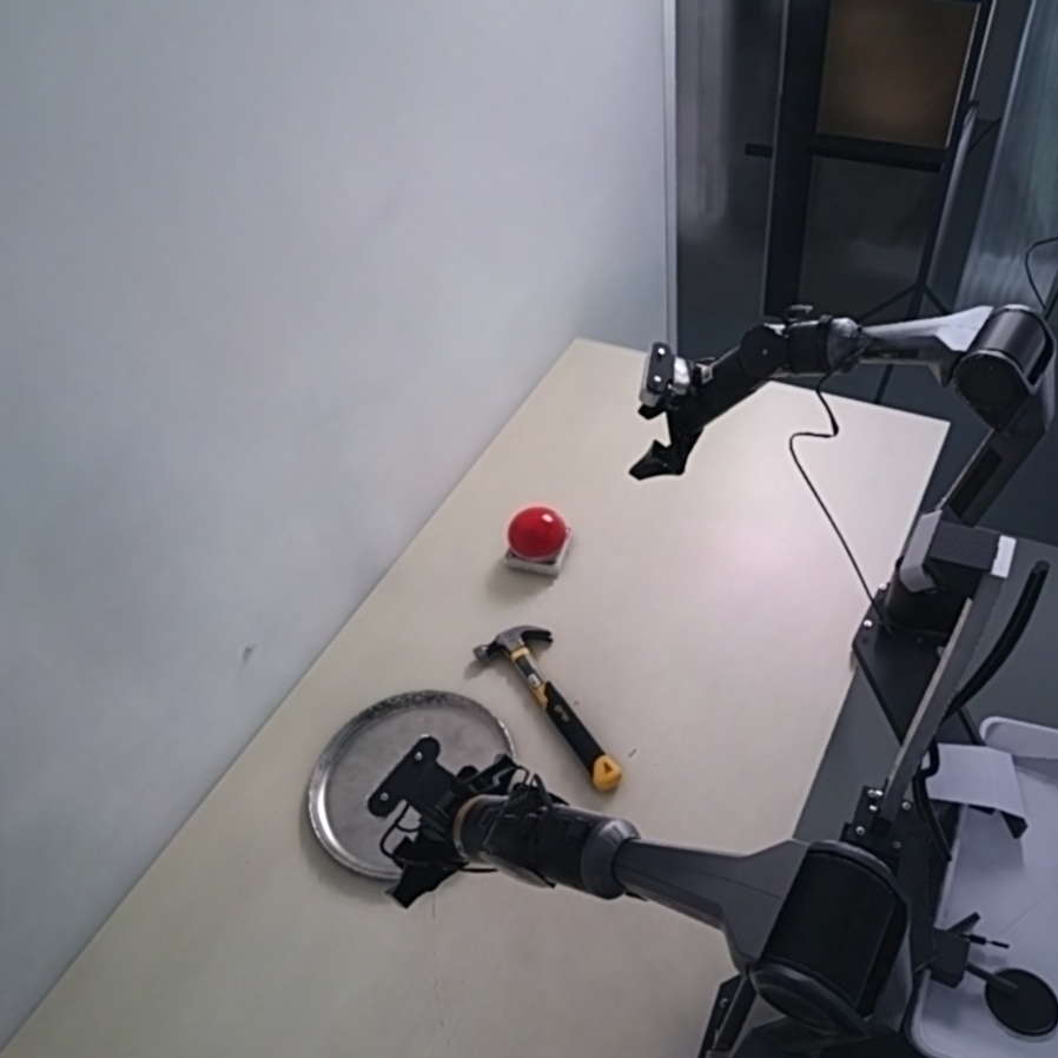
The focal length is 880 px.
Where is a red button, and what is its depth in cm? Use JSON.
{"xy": [529, 549], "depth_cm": 128.6}
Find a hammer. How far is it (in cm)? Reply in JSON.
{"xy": [513, 649], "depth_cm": 121.3}
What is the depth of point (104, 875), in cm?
101.2
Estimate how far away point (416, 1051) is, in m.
0.925
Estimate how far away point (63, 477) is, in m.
0.815
